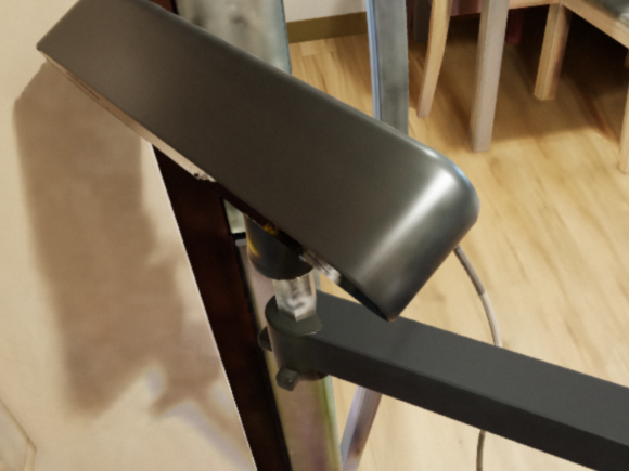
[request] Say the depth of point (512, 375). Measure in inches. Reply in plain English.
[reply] It's about 9.4 inches away.
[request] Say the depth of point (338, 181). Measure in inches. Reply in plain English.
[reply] It's about 6.1 inches away.
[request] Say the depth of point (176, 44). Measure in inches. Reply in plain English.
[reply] It's about 8.2 inches away.
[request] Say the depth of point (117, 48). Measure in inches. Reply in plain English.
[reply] It's about 8.6 inches away.
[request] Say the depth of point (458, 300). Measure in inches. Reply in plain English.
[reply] It's about 72.7 inches away.
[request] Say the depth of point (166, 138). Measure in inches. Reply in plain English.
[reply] It's about 7.4 inches away.
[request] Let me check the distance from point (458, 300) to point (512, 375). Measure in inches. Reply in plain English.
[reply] About 64.7 inches.
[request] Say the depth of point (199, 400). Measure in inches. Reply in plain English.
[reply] Its depth is about 18.3 inches.
